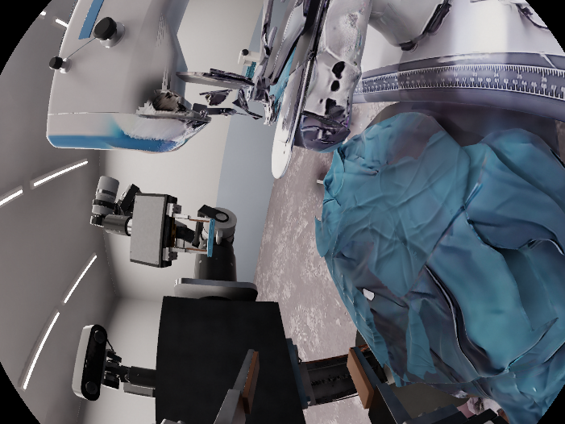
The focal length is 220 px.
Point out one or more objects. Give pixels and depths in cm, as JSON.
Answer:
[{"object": "white industrial sewing machine", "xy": [92, 102], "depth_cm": 12.2}]

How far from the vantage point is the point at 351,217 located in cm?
33.0

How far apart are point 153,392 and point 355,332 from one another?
4.179 ft

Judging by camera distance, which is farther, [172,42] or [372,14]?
[372,14]

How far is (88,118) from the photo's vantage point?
126 mm

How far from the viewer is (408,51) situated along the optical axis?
207mm

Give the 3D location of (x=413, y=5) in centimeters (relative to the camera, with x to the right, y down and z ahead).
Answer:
(14.5, -23.5, 14.0)

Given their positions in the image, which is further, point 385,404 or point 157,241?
point 157,241

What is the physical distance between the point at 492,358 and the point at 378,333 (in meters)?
0.18

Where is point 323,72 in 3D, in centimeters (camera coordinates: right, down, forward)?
(3.6, -12.5, 16.9)

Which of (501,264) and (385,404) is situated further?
(501,264)

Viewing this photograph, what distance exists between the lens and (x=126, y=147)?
0.497ft

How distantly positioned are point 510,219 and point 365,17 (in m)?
0.23

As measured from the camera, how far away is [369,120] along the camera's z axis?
55.70 inches

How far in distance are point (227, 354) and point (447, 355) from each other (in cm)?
34.9

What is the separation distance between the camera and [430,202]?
0.658 ft

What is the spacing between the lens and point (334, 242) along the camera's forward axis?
37.2cm

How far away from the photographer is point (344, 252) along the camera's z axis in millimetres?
346
